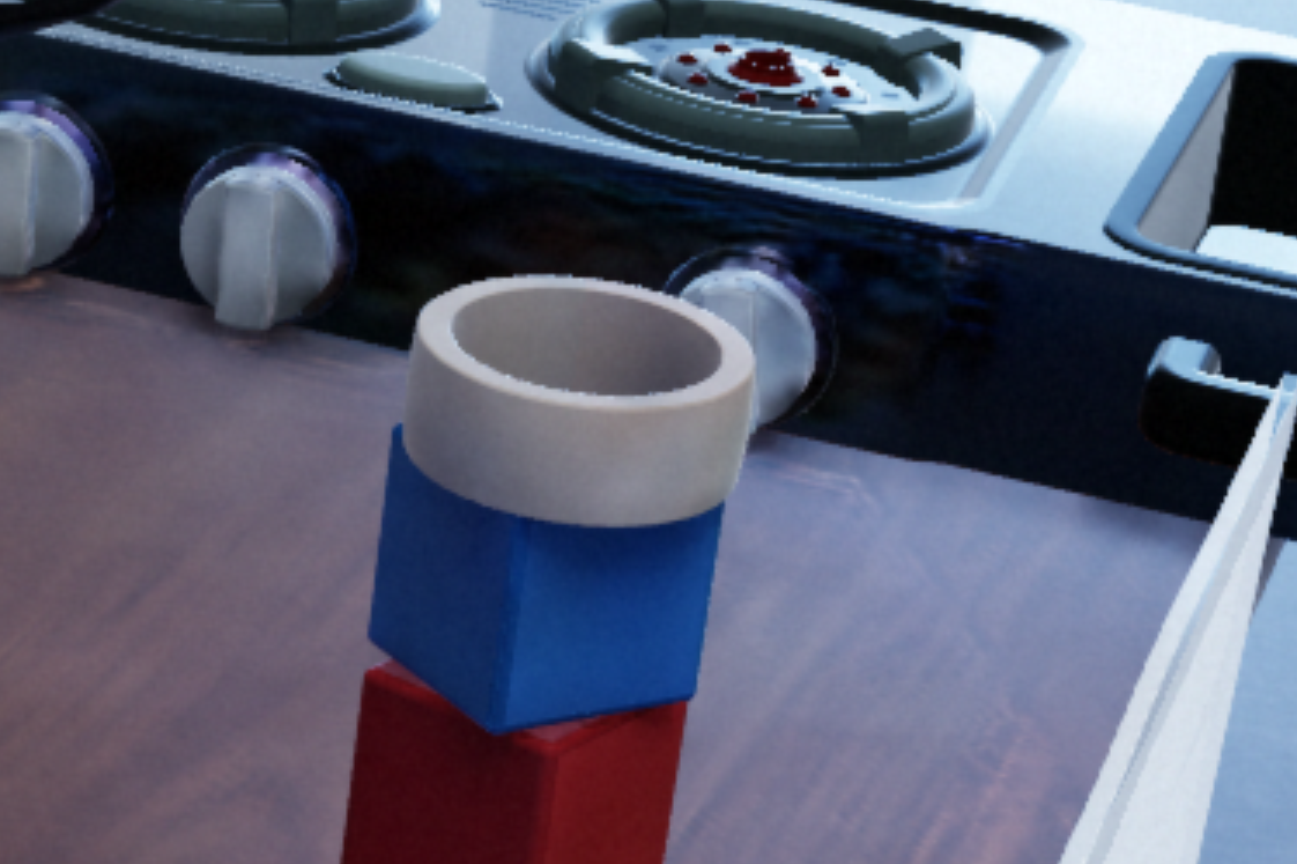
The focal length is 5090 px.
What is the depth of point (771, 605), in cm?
87.5
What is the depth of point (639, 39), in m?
1.004
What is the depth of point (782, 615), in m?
0.871
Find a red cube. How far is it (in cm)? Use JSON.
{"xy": [563, 824], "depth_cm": 61.1}
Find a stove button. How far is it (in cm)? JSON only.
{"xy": [407, 85], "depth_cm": 95.6}
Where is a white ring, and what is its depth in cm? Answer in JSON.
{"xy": [653, 383], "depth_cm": 61.3}
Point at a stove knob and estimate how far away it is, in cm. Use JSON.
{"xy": [29, 171], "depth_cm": 94.5}
